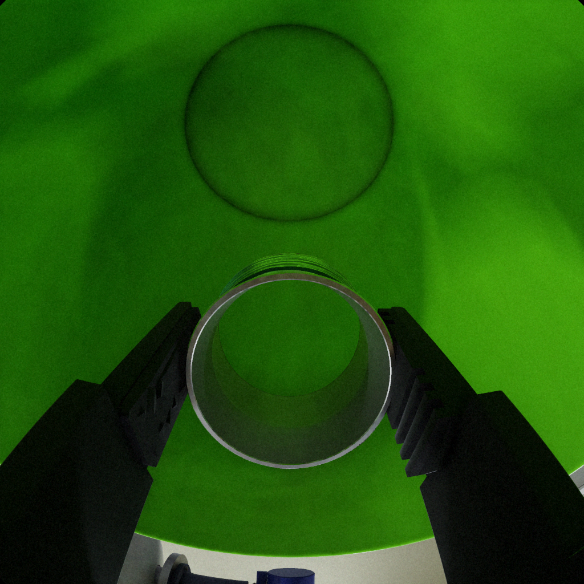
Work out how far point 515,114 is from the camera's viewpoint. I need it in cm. 9.6 cm.
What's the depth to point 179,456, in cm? 10.7 cm.
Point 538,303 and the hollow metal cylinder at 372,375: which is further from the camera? Point 538,303.
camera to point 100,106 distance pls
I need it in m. 0.126 m.
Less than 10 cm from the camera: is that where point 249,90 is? No.
